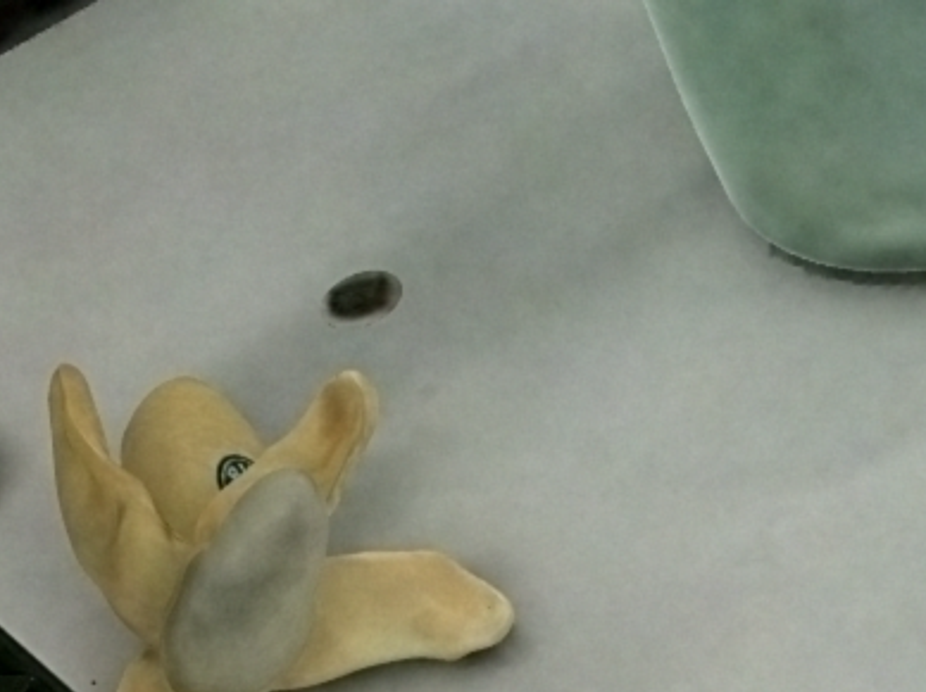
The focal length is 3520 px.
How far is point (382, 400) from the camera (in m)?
0.867
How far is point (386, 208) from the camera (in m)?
0.928
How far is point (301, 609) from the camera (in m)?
0.752
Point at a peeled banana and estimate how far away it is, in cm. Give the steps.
Position in the image: (255, 586)
Endpoints: (140, 638), (500, 592)
Size in pixels = sqrt((500 - 140)**2 + (638 - 592)**2) = 363 px
True size ~ 8.0 cm
Depth = focal length * true size / size in pixels = 3520 * 8.0 / 363 = 77.6 cm
